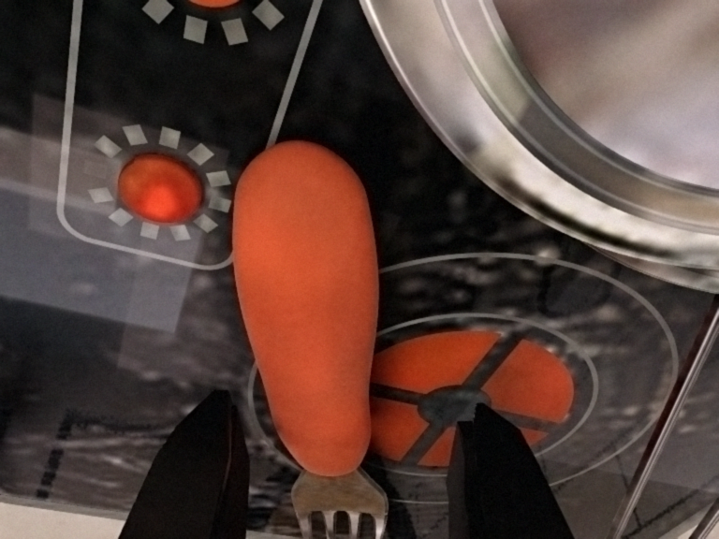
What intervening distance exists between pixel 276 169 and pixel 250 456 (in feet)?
0.294

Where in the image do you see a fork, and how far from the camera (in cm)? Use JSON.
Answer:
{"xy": [316, 266], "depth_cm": 9.8}

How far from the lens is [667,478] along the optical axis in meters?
0.169

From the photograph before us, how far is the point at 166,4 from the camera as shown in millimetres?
83

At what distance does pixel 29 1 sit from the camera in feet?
0.270

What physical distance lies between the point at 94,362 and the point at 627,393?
112 mm

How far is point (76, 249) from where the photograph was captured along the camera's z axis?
4.39 inches

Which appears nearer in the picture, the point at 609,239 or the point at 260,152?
the point at 609,239

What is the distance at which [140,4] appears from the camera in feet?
0.272

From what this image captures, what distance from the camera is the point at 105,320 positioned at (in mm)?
124

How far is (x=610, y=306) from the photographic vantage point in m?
0.123

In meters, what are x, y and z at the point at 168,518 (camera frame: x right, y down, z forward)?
(-0.029, 0.038, 0.102)

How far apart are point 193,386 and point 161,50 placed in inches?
2.95

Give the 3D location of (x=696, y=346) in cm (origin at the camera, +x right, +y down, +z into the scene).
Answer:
(4.4, 1.0, 8.6)

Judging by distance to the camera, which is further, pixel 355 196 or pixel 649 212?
pixel 355 196

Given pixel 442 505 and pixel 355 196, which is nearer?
pixel 355 196

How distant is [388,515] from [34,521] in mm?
102

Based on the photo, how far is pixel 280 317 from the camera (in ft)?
0.341
